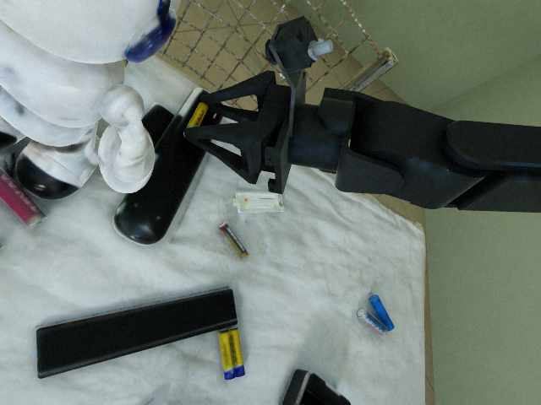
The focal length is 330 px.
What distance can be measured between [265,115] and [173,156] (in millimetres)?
96

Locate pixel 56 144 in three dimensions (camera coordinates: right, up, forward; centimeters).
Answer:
(-13.9, 3.8, 21.5)

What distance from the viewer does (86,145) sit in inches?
9.40

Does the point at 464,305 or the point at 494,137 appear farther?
the point at 464,305

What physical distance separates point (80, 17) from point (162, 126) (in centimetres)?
21.9

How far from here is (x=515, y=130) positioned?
27.6 centimetres

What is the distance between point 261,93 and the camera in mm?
310

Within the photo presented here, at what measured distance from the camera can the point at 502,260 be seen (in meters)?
1.68

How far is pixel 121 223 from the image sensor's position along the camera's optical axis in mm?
273

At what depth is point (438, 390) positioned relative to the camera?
170.1 centimetres

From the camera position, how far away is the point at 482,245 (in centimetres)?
177.8

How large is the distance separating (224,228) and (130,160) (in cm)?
14.7

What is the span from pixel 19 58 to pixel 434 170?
0.28 meters

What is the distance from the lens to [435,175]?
0.27 m

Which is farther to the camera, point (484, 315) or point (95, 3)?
point (484, 315)

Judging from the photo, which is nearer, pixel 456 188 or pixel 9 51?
pixel 9 51

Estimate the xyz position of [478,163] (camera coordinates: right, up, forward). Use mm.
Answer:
(159, 30, 254)
